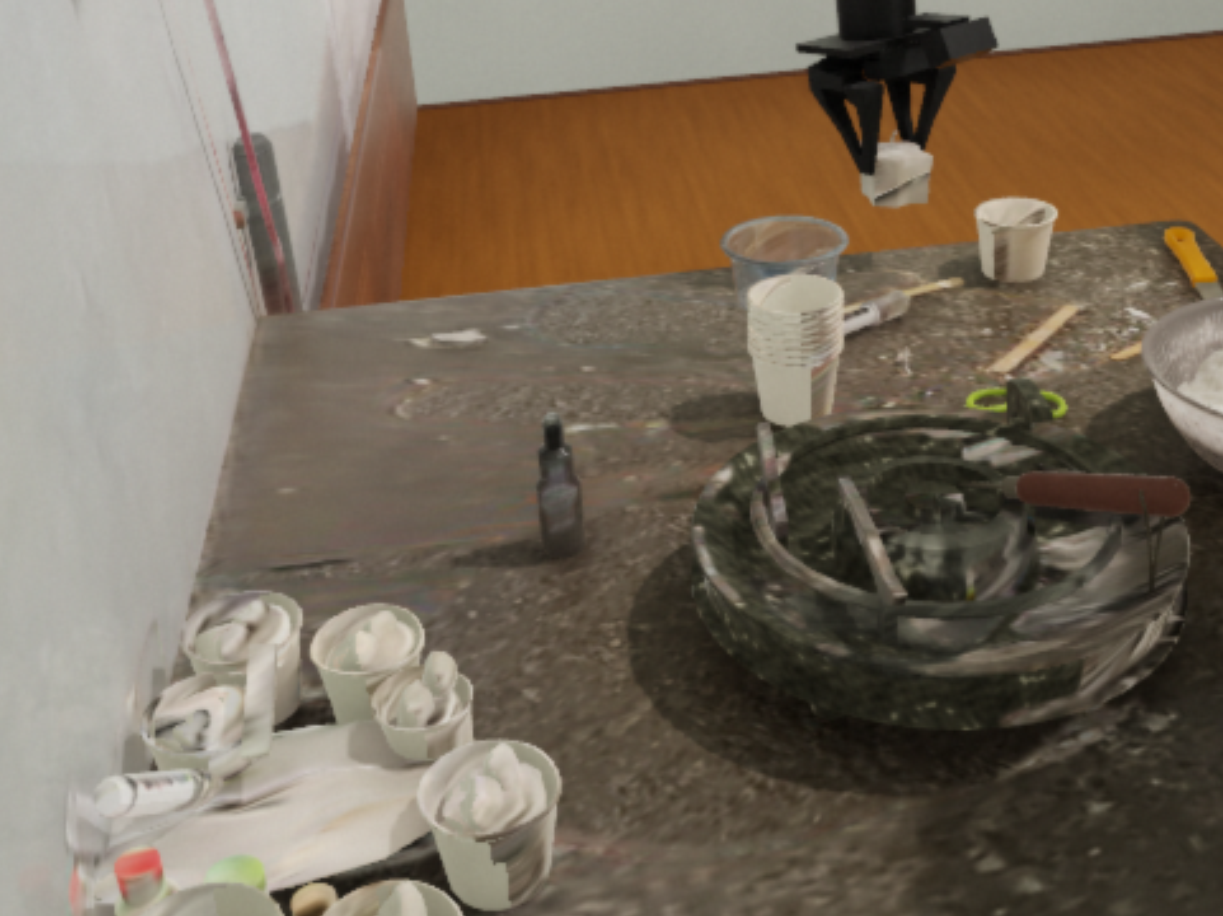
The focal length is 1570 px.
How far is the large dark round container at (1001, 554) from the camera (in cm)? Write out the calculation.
True size ~ 24.5 cm
Endpoints: (697, 608), (1184, 523)
Size in the image = sqrt((1184 - 697)**2 + (608 - 523)**2) = 494 px
Distance = focal length * true size / size in the image = 1570 * 24.5 / 494 = 77.9 cm
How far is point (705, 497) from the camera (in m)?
0.829
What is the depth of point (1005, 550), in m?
0.759
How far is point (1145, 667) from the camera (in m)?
0.722
